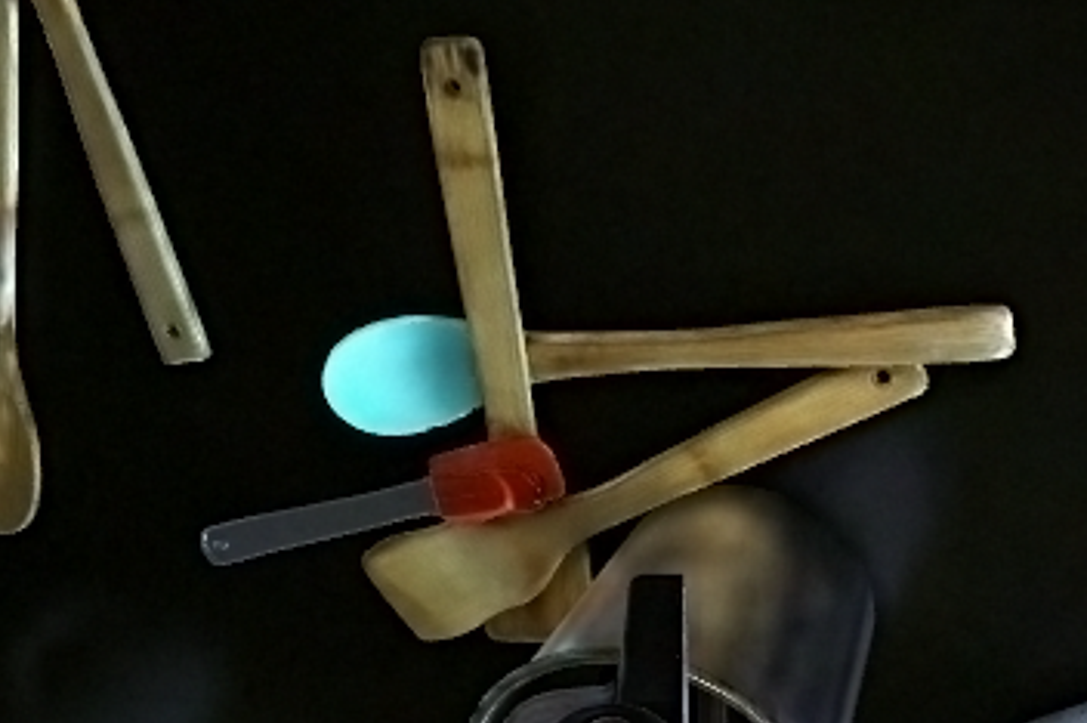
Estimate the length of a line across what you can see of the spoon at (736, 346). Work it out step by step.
Actual size ≈ 21.4 cm
Opposite edges: (525, 359), (1012, 330)
Apparent size = √((1012 − 525)² + (359 − 330)²) = 488 px
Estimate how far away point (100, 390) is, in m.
0.646
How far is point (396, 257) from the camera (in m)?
0.565
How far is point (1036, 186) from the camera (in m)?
0.475
